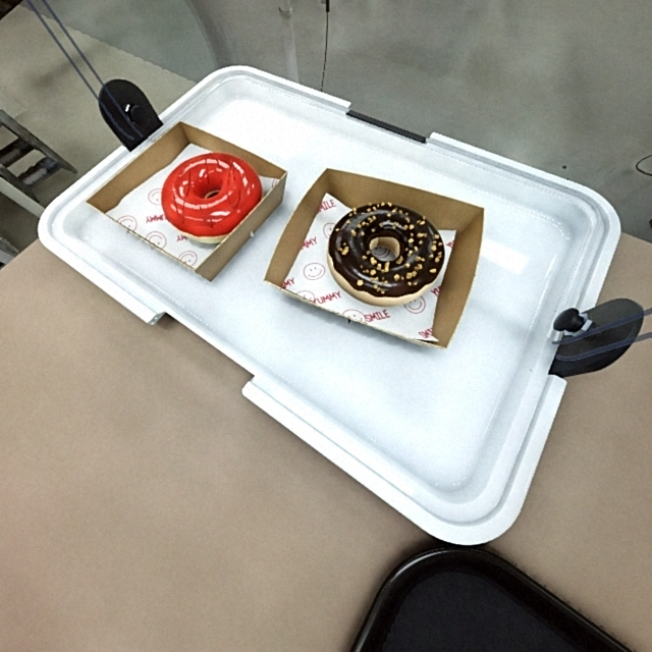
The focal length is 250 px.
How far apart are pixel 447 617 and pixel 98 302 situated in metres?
0.356

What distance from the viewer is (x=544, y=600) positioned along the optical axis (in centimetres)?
14.2

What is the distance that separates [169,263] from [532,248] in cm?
33.8

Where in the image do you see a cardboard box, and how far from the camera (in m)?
(367, 192), 0.235 m

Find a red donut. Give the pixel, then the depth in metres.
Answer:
(227, 169), 0.228 metres

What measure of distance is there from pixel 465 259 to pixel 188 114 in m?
0.346

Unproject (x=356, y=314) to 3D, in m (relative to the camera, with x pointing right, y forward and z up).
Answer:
(0.023, 0.194, 0.009)

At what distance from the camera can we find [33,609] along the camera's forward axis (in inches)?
6.40

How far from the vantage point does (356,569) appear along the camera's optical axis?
0.161m

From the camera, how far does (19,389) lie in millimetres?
213

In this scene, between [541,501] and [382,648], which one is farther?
[541,501]

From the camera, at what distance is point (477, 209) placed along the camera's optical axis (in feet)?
0.685

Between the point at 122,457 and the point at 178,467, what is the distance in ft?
0.148

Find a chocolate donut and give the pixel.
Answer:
(415, 270)

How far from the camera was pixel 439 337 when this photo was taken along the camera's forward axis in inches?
7.24

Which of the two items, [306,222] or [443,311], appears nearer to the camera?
[443,311]

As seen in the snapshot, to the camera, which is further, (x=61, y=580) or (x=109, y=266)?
(x=109, y=266)

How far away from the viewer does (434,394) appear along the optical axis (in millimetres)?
190

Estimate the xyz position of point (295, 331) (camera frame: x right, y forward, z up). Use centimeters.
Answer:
(-2.5, 21.3, -0.5)

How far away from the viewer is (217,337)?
207mm
